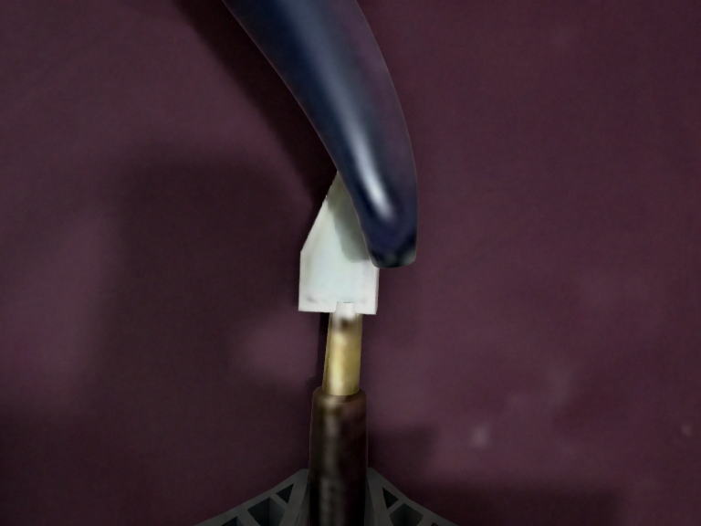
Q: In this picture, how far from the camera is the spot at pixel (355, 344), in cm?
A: Looks like 10.5 cm.
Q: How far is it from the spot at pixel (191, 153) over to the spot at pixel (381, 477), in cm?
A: About 6.8 cm apart.
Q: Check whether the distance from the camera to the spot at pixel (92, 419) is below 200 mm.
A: Yes
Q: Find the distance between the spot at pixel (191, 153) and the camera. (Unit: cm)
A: It's about 11.2 cm away.
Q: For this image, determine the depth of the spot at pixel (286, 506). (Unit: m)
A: Looks like 0.093 m.
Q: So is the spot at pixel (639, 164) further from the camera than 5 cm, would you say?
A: Yes
